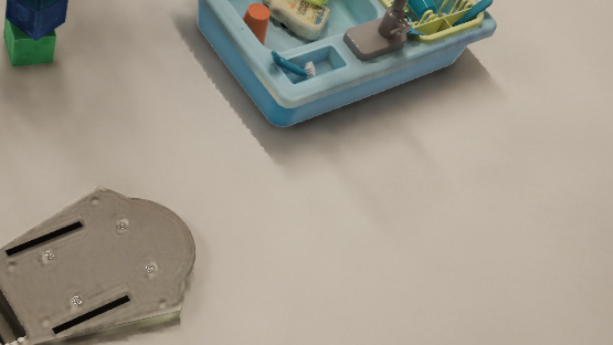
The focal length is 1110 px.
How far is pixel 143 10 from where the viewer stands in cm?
158.4

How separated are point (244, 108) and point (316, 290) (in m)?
0.291

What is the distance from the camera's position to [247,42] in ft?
4.801

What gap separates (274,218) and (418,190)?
0.706ft

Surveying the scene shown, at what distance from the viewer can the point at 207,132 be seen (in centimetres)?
148.2

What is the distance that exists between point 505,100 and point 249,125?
41.1 centimetres

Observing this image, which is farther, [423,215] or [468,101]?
[468,101]

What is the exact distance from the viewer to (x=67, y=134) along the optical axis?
1.422m

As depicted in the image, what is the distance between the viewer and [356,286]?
1394mm

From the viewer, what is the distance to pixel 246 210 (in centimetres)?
142.2

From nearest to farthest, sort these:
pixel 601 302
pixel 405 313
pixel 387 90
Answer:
pixel 405 313
pixel 601 302
pixel 387 90

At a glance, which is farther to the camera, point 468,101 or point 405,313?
point 468,101

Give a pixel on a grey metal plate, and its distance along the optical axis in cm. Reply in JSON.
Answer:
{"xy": [135, 251], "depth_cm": 131.9}

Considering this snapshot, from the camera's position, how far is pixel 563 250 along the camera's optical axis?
1.518 metres

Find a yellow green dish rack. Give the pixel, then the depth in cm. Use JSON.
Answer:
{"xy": [431, 25], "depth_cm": 158.0}

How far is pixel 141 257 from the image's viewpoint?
1317mm

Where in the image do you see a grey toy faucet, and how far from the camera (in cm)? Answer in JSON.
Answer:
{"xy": [392, 24], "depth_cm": 149.3}

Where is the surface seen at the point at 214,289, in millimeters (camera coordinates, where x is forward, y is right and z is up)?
(1341, -109, -139)

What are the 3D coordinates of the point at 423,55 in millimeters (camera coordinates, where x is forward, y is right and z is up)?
(1539, 163, 162)

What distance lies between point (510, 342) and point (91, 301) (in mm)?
524
